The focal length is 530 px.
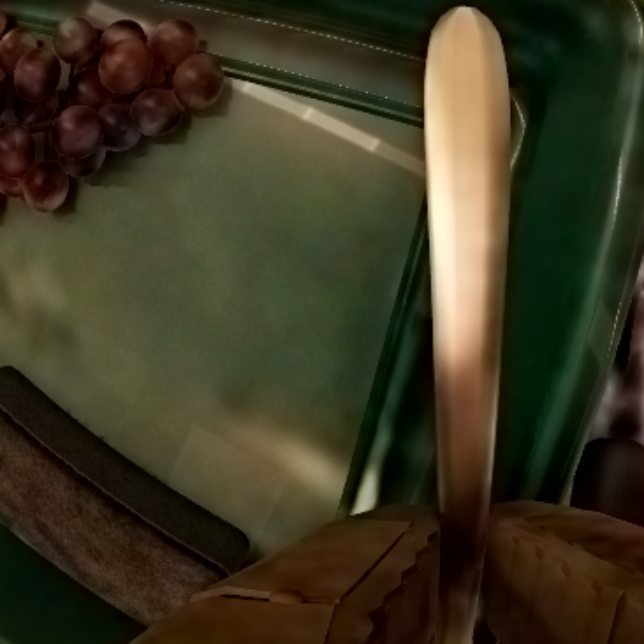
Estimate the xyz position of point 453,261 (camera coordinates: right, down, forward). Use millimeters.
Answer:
(19, -9, 76)

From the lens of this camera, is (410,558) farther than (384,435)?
No

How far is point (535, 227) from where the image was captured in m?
0.141

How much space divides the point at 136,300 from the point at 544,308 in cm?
14.1

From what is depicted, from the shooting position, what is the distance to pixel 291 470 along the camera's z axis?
19.4cm

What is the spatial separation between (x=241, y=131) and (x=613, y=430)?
154 millimetres

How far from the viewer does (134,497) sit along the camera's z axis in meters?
0.183

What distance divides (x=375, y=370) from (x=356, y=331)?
1.5 centimetres

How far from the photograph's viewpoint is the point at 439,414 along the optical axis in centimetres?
7.8

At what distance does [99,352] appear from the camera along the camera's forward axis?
0.197 meters

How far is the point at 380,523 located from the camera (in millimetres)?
71

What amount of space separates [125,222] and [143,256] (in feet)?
0.047

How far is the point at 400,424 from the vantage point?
185 mm

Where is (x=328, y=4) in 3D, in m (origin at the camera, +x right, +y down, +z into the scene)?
(0.000, -0.103, 0.153)

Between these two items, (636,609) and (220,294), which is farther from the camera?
(220,294)

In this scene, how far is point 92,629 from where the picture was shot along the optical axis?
0.580ft
